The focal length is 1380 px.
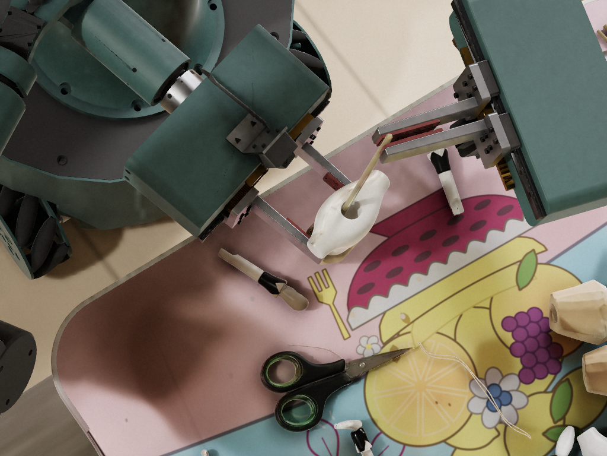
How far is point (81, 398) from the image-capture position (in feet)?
3.390

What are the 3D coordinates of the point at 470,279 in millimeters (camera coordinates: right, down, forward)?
(135, 42, 1109)

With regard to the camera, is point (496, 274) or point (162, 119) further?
point (162, 119)

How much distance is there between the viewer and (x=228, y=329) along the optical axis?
1.066 metres

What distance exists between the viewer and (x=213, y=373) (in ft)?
3.460

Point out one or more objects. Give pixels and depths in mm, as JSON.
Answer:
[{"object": "jointed puppet limb", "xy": [364, 448], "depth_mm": 1045}, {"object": "black scissors", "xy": [306, 394], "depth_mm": 1052}, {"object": "thin tan rod", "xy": [363, 181], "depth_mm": 931}]

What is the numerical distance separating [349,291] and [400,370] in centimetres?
7.4

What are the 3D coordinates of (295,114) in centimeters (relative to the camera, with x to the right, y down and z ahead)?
(-0.6, -8.5, 103.7)

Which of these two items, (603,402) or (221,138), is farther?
(603,402)

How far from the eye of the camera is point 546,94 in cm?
86.5

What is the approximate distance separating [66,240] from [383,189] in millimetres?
799

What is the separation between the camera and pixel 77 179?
1.593m

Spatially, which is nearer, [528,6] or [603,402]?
[528,6]

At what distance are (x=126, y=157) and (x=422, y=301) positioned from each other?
2.005 feet

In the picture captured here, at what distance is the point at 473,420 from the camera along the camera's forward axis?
42.47 inches

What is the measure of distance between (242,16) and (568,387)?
755 millimetres

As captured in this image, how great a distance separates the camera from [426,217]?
3.665 feet

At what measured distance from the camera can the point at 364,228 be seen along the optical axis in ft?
3.277
